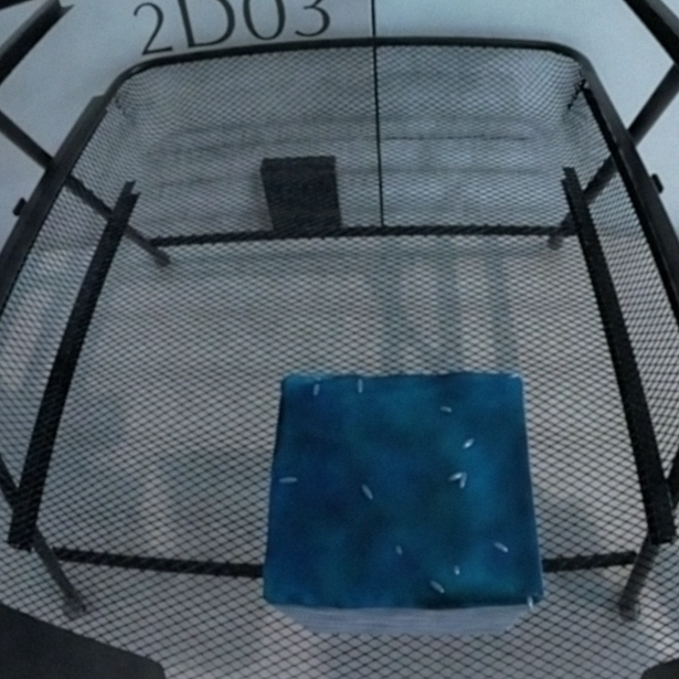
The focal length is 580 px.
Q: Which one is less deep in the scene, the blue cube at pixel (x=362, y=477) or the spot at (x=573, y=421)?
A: blue cube at pixel (x=362, y=477)
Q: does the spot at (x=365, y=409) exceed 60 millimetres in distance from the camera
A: yes
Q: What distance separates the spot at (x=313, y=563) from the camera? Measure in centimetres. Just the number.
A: 11.3
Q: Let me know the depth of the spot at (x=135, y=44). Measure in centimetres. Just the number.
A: 31.8
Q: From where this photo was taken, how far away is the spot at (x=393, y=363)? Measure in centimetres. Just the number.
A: 34.1
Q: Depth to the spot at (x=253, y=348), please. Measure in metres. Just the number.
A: 0.359
